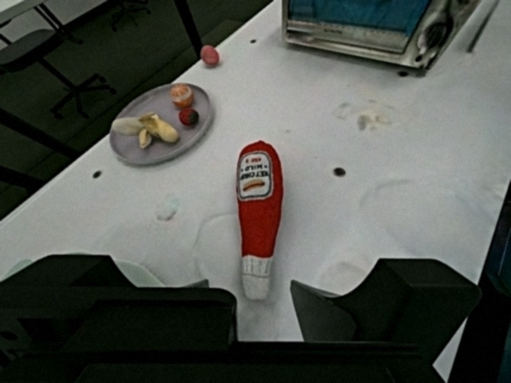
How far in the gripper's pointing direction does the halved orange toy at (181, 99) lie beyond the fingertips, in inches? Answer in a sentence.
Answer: Ignoring sideways offset, the halved orange toy at (181, 99) is ahead of the fingertips along the gripper's pointing direction by 13.9 inches.
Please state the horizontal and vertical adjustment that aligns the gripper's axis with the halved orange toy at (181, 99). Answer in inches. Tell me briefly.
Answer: Move the gripper 7.0 inches left and 8.1 inches up.
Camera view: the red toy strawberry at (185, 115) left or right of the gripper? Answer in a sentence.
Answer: The red toy strawberry at (185, 115) is positioned to the gripper's left.
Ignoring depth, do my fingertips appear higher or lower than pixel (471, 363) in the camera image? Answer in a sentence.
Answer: The fingertips are higher in the camera image.
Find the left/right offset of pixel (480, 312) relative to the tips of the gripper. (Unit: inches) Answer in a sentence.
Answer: Lining my fingers up with pixel (480, 312) takes a sideways move of 13.8 inches right.
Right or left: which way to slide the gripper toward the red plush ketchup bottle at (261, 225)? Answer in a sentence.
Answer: Aligning the TCP with the red plush ketchup bottle at (261, 225) requires a shift to the right.
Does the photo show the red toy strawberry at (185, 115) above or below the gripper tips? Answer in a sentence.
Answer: In the photo, the red toy strawberry at (185, 115) is above the gripper tips.
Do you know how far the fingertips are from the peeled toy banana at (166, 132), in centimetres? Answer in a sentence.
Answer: The peeled toy banana at (166, 132) lies roughly 35.0 centimetres from the fingertips.
